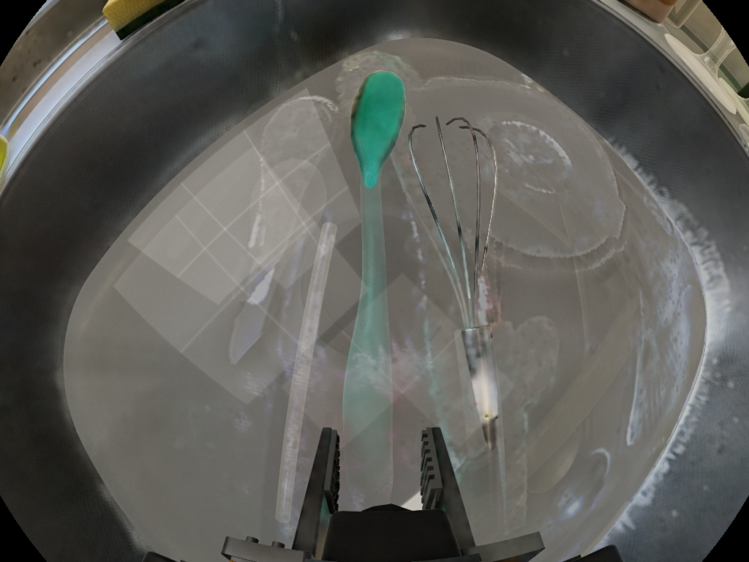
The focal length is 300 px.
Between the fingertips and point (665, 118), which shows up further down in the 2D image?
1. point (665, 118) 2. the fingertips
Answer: 2.
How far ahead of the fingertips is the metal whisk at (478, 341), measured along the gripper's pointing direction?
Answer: 0.9 centimeters
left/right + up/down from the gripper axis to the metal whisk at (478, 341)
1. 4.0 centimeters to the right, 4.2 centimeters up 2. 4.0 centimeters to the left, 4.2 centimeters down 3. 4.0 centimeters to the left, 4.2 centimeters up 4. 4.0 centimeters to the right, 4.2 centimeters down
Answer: 1.
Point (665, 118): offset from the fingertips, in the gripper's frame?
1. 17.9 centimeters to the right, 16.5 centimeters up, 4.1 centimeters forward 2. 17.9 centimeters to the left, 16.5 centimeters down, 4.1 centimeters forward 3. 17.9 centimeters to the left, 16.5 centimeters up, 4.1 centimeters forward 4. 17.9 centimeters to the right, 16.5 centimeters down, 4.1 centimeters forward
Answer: 1.
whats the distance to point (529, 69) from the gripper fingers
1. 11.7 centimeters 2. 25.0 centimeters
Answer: 2.
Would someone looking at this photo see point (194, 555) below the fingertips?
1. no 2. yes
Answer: 2.
